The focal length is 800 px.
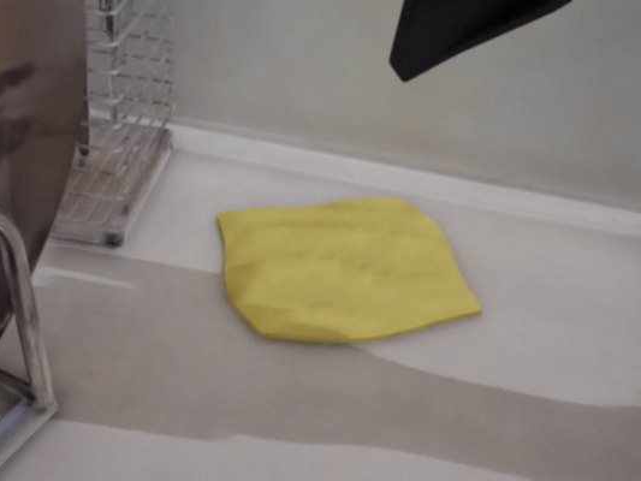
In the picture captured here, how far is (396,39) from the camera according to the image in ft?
1.114

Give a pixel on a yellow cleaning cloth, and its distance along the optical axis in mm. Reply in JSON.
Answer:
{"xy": [399, 279], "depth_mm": 543}

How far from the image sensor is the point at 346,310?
0.518m

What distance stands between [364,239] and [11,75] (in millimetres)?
270

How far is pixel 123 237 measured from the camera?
1.840 ft

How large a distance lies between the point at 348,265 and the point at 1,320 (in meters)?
0.226

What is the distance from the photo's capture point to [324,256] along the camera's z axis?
1.784ft

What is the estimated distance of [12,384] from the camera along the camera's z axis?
0.430 m

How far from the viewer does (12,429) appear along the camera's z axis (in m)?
0.414

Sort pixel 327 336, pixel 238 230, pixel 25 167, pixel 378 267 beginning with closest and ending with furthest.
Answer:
pixel 25 167, pixel 327 336, pixel 378 267, pixel 238 230

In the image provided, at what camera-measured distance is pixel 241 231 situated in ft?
1.901

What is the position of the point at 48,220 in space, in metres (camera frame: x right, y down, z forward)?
(-0.141, -0.010, 0.414)

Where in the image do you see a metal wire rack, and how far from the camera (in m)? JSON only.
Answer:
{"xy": [113, 159], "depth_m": 0.625}

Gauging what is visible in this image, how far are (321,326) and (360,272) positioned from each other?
5.2cm

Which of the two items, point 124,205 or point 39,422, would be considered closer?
point 39,422

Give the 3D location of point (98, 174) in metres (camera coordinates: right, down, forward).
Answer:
(-0.168, -0.050, 0.604)

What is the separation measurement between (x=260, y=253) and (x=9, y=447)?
0.683 feet

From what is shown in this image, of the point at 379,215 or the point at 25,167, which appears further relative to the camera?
the point at 379,215

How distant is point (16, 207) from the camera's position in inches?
15.23
